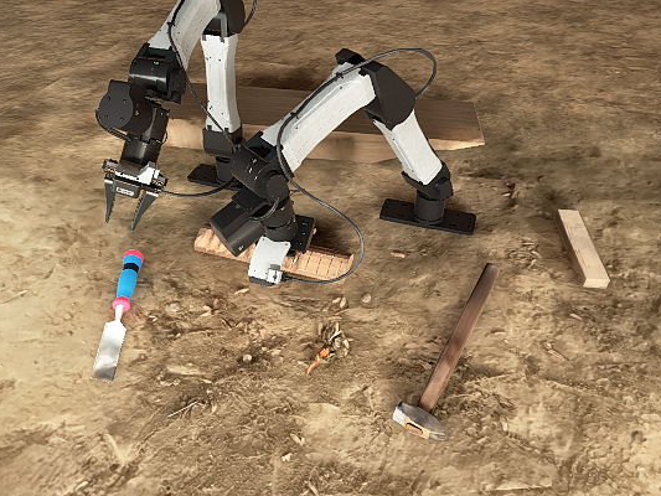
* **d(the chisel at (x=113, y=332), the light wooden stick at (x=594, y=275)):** 34.1 in
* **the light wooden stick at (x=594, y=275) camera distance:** 41.5 in
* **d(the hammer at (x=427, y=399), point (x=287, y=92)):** 38.1 in
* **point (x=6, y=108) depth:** 62.6 in
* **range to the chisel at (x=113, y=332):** 36.4 in
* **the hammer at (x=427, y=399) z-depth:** 33.1 in
